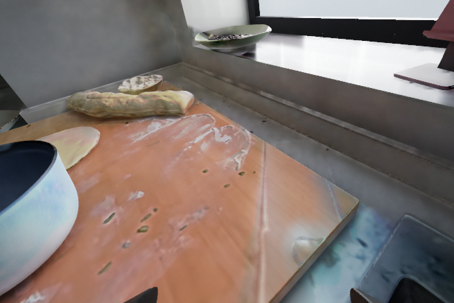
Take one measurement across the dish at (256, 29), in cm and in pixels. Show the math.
True size ≈ 18.3 cm
Edges: (196, 41), (268, 33)
Apparent size = √((268 − 196)² + (41 − 33)²) = 72 px
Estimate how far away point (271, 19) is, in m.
0.65
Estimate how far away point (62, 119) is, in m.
0.51
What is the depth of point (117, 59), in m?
0.62
